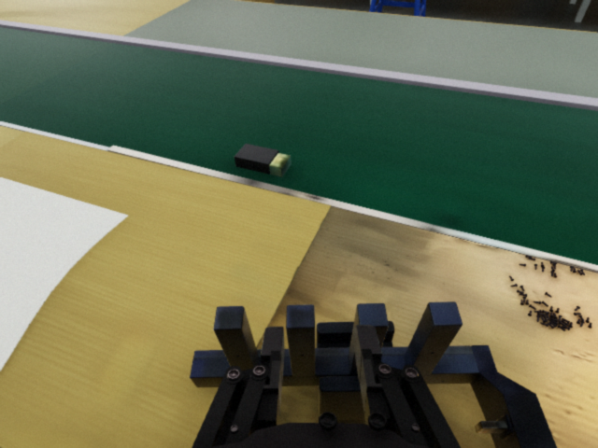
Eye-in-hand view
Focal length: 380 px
The range from the camera to the point at (520, 427) is 22 cm.
Depth-wise, of the point at (12, 147) and the point at (511, 333), the nearer is the point at (511, 333).
The range from the camera to the point at (9, 260) is 42 cm.
The point at (155, 23) lies at roughly 96 cm from the camera.
